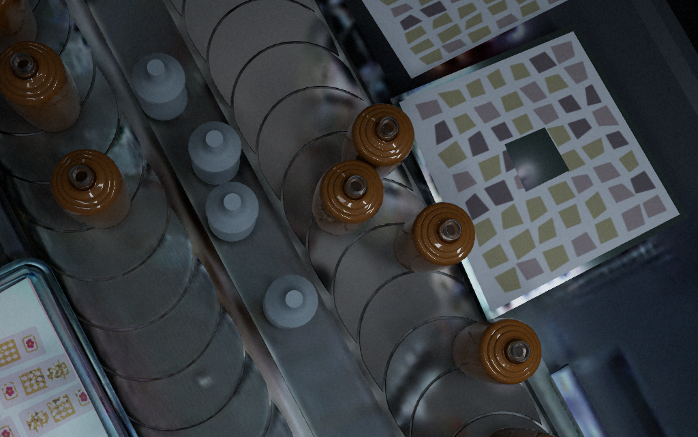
Give me the direct distance from the spot at pixel 28,386 to the white bottle located at 230,221. Measure in cm. A rough figure will do. Tell me briefly.
=> That's roughly 34 centimetres.
Estimate the camera's range to the amber bottle located at 20,68. Measure in cm. A rough figure will do. Tell me briefly.
=> Close to 96 centimetres.
Along the viewing direction, how far away is the spot at pixel 28,386, in cm? A rough figure will do. Tell me briefly.
=> It's roughly 106 centimetres from the lens.
